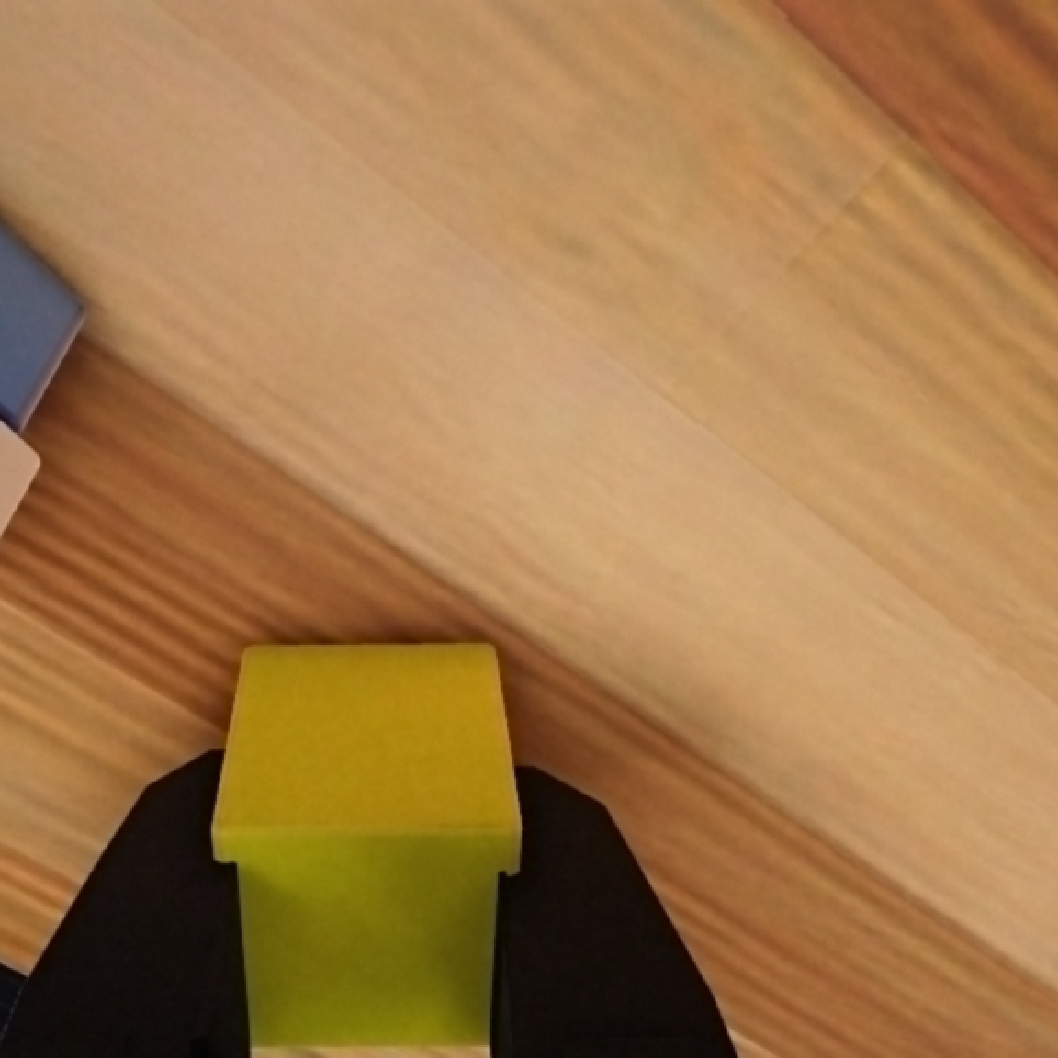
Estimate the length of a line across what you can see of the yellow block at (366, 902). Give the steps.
Physical span ~ 4.0 cm
Edge pixels: (364, 645), (368, 1046)
Apparent span = sqrt((368 - 364)**2 + (1046 - 645)**2) = 401 px
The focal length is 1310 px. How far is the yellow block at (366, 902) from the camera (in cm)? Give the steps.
Distance = focal length * physical span / apparent span = 1310 * 4.0 / 401 = 13.1 cm
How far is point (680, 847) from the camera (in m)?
0.158
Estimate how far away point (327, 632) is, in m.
0.142
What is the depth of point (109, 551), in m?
0.137
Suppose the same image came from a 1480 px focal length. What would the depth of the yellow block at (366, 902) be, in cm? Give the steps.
Distance = focal length * physical span / apparent span = 1480 * 4.0 / 401 = 14.8 cm
